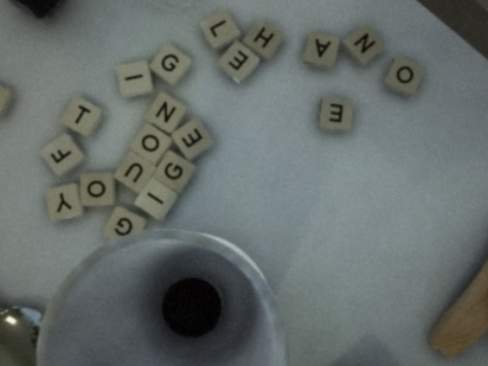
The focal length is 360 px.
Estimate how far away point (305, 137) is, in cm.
22.3
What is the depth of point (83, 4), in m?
0.228
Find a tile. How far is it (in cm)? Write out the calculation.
Position in the image: (140, 75)
Endpoints: (118, 81), (151, 75)
Span in the image = √((151 - 118)² + (81 - 75)²) = 34 px
Real span ≈ 2.0 cm
Depth = focal length × real span / span in the image = 360 × 2.0 / 34 = 21.2 cm
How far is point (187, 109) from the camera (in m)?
0.222
